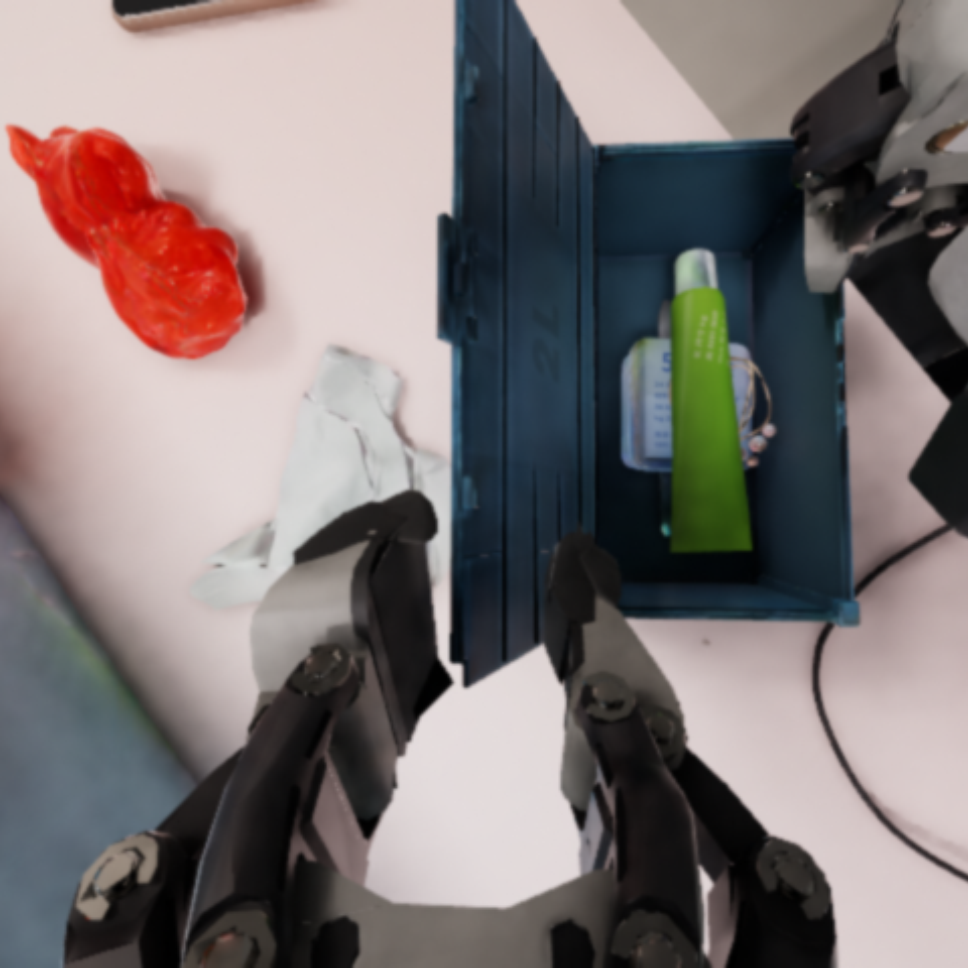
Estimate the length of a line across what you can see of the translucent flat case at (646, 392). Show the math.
Actual size: about 7.0 cm
Edge pixels: (646, 339), (646, 469)
Size in the image = 469 - 339 = 130 px
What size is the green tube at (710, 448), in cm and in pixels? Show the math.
Actual size: about 13.4 cm
Edge pixels: (709, 286), (711, 550)
Size in the image = sqrt((711 - 709)^2 + (550 - 286)^2) = 264 px
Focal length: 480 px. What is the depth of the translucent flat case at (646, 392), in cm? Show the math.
Distance = focal length * actual size / size in the image = 480 * 7.0 / 130 = 25.8 cm
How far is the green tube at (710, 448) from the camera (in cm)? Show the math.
Distance = focal length * actual size / size in the image = 480 * 13.4 / 264 = 24.4 cm
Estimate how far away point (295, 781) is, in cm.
6.1
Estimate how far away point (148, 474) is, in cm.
30.7
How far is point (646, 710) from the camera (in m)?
0.084
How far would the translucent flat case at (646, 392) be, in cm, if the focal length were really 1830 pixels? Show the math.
Distance = focal length * actual size / size in the image = 1830 * 7.0 / 130 = 98.5 cm
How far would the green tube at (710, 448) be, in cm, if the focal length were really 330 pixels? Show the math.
Distance = focal length * actual size / size in the image = 330 * 13.4 / 264 = 16.8 cm
